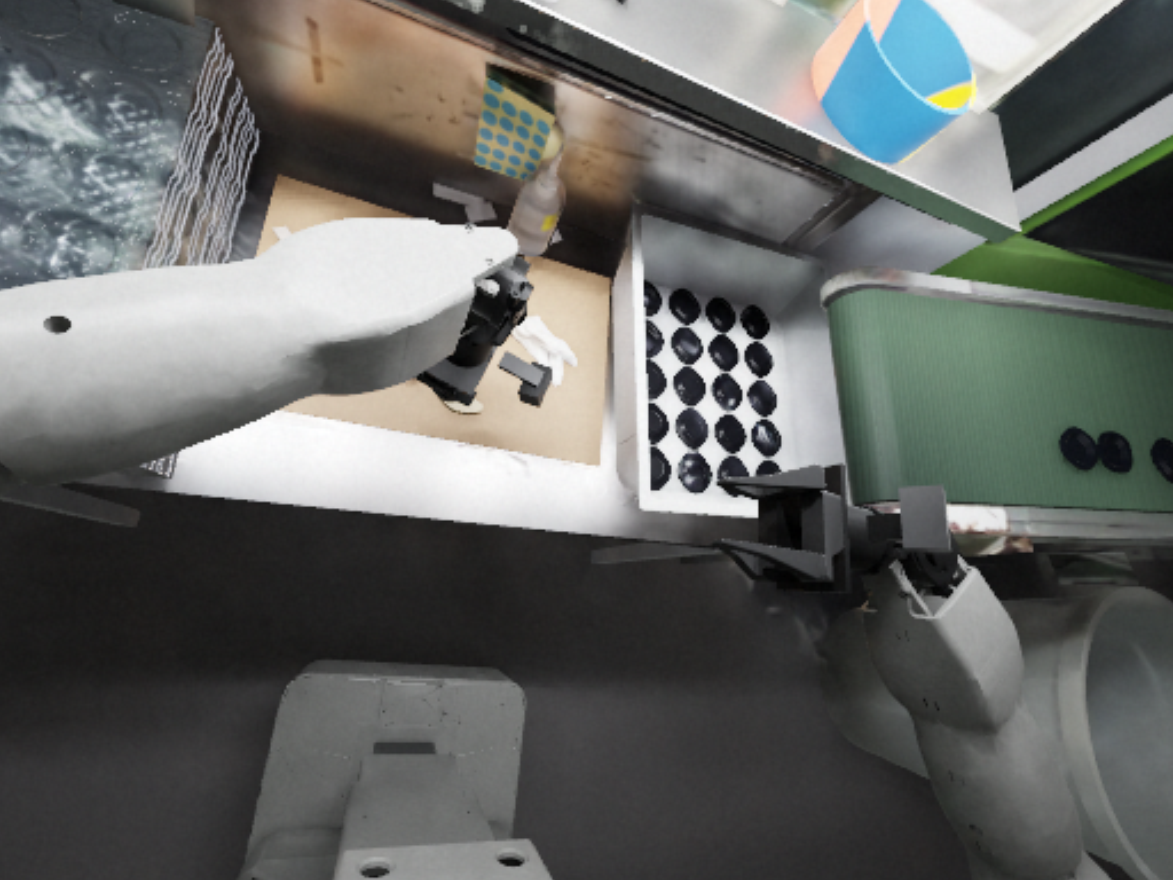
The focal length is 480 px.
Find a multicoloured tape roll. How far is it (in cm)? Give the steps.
Location: (887, 81)
Endpoints: (840, 24), (944, 128)
Size in pixels = sqrt((944 - 840)**2 + (128 - 24)**2) = 147 px
Real size ~ 13.4 cm
Distance = focal length * real size / size in pixels = 480 * 13.4 / 147 = 43.8 cm
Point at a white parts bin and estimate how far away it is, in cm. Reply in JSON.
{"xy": [725, 264], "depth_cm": 81.0}
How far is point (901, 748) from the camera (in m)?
1.41
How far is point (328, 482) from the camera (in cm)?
59.4
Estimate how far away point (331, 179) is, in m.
0.68
